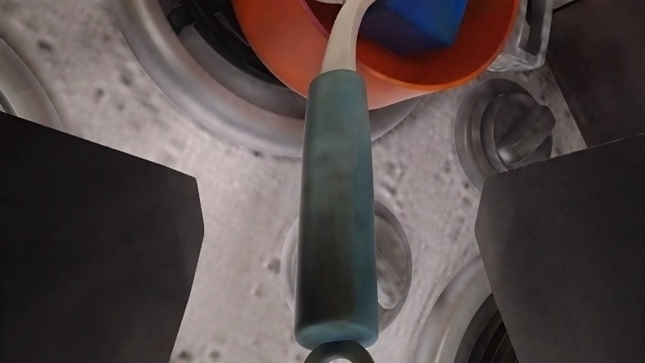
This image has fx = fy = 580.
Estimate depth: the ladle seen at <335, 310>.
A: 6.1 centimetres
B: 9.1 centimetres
B
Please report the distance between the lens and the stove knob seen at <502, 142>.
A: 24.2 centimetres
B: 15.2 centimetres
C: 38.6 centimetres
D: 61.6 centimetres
A
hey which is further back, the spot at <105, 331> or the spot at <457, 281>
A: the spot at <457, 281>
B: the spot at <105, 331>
A
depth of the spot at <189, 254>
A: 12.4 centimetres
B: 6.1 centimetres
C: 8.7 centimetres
C
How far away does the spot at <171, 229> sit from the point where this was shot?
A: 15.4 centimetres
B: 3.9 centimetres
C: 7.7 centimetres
C
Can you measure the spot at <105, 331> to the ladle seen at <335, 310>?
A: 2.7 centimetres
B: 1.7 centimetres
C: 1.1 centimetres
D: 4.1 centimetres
D
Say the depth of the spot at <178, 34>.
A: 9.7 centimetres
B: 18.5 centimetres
B
